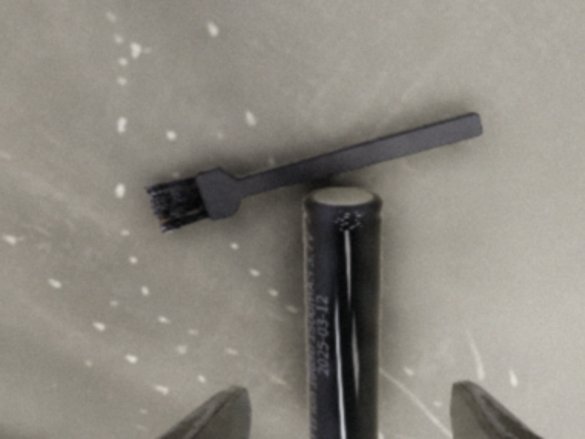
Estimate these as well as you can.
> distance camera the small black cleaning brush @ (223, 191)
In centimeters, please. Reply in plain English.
The depth is 15.7 centimetres.
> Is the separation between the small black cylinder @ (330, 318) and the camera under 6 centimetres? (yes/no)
No.
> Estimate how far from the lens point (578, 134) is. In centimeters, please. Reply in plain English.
I'd estimate 14.9 centimetres.
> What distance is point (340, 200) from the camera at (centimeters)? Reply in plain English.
Roughly 14.5 centimetres.
